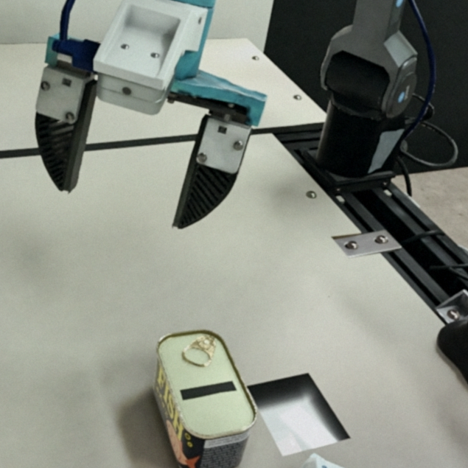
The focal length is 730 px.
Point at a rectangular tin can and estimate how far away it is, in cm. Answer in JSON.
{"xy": [202, 438], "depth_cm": 50.1}
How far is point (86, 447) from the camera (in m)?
0.536
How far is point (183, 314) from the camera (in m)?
0.667
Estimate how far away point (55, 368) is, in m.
0.594
